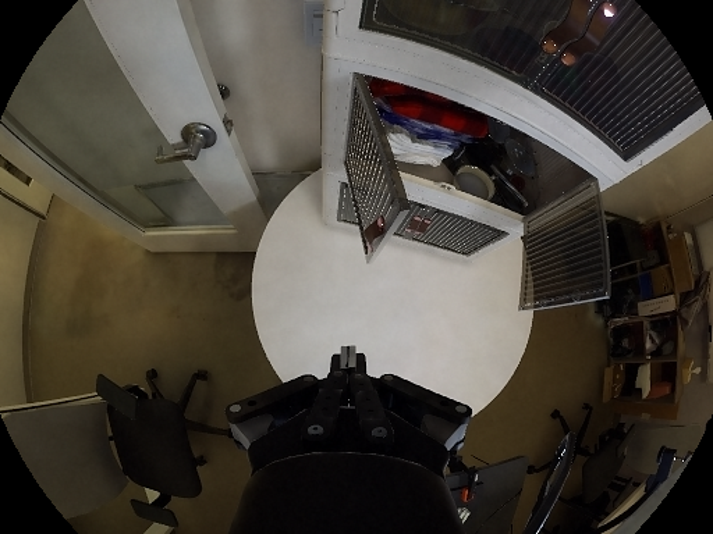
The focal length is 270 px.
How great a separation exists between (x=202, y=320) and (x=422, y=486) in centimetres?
155.9

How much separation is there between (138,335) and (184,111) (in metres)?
1.487

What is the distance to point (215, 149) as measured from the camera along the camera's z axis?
0.560 meters

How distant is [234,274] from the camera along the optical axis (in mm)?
1394

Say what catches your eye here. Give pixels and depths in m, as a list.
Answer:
- storage cabinet (567, 181): 0.385 m
- black utensil (497, 184): 0.493 m

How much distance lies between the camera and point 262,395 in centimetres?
12.2

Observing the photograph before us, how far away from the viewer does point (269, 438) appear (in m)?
0.092

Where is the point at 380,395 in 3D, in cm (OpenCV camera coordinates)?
(1.4, 7.4, 14.0)

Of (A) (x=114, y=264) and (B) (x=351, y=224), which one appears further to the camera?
(A) (x=114, y=264)

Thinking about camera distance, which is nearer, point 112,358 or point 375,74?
point 375,74

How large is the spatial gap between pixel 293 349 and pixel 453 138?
0.618m

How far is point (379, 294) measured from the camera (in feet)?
2.378

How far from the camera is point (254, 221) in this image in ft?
3.350

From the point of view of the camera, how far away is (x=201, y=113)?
1.418ft

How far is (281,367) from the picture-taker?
65.0 cm

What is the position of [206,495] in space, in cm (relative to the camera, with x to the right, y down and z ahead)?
(-93.7, 143.4, 102.9)

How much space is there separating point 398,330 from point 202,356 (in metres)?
1.175

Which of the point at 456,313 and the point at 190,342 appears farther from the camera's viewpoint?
the point at 190,342
